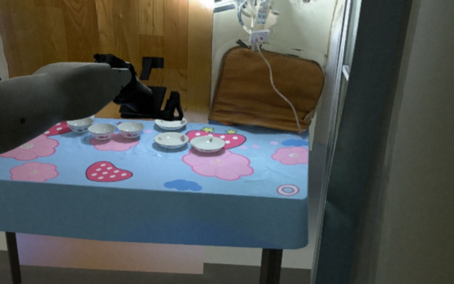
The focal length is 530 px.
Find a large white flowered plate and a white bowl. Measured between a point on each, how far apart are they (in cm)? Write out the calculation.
Large white flowered plate: at (211, 145), depth ≈ 173.1 cm
White bowl: at (127, 130), depth ≈ 179.2 cm
Offset across the image ≈ 29.0 cm
Depth offset = 179.2 - 173.1 = 6.1 cm
Distance = sqrt(offset across the image^2 + depth offset^2) = sqrt(29.0^2 + 6.1^2) = 29.6 cm
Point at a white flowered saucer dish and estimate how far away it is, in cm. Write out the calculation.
Pixel: (179, 139)
Opposite edges: (154, 140), (188, 140)
Size in the image = 188 - 154 = 34 px
True size ≈ 11.2 cm
Distance = focal length * true size / size in the image = 530 * 11.2 / 34 = 174.6 cm
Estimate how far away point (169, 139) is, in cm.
175.6
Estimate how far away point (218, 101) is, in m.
1.960
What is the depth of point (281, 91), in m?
1.940
